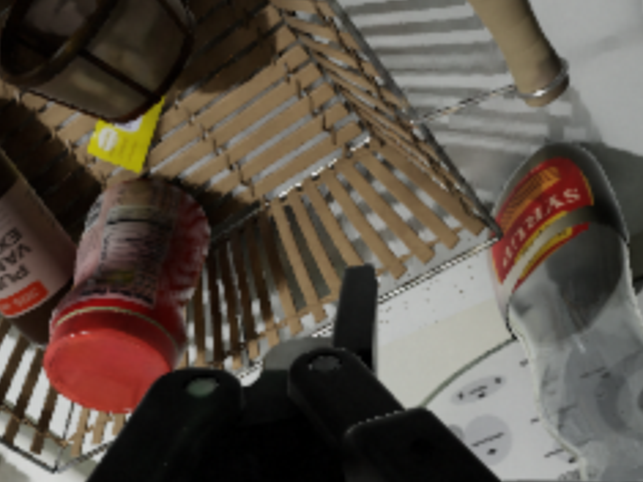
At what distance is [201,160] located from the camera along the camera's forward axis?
47.4cm

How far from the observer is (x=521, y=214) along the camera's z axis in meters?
0.44

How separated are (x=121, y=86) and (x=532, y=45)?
183 millimetres

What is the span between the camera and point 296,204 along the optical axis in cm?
47.2

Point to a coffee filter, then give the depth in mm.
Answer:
(135, 47), 352 mm

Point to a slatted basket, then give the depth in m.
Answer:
(543,83), 0.292 m

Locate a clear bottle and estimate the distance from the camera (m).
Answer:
(589, 338), 0.353 m

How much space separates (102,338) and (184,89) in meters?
0.14

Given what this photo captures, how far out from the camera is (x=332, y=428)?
0.10m

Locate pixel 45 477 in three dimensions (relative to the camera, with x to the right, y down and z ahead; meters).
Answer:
(-0.230, 0.199, 0.664)

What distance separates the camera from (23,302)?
1.473 feet

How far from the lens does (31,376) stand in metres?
0.51

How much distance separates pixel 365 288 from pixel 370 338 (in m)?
0.02

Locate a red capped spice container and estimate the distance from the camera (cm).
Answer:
[157, 272], 42.0 cm

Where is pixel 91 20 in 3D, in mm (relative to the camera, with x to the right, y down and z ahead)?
(-93, -90, 332)

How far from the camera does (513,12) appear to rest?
27.7cm

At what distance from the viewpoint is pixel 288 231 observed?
46.7 centimetres

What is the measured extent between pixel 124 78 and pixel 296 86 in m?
0.11
